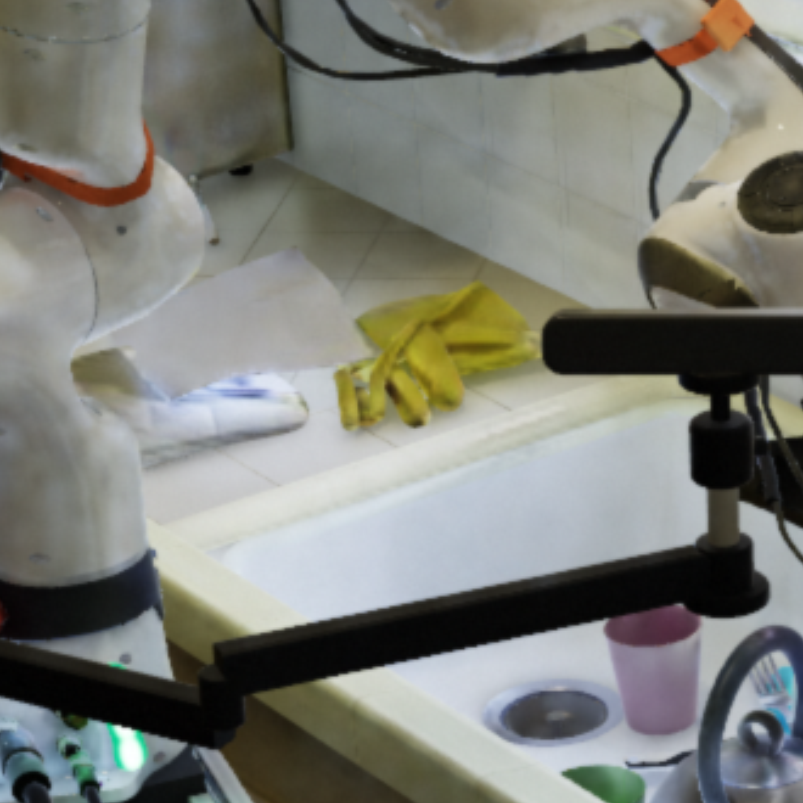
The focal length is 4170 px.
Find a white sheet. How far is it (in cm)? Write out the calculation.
Pixel: (215, 329)
Edges: (127, 345), (342, 300)
Size in the image = √((342 - 127)² + (345 - 300)²) = 220 px
Actual size ≈ 18.6 cm
Distance from the camera = focal length × actual size / size in the image = 4170 × 18.6 / 220 = 352.6 cm
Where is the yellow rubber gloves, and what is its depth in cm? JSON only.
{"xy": [444, 341], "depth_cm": 343.2}
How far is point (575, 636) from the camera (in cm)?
342.2
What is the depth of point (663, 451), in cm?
344.9
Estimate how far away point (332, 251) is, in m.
3.723
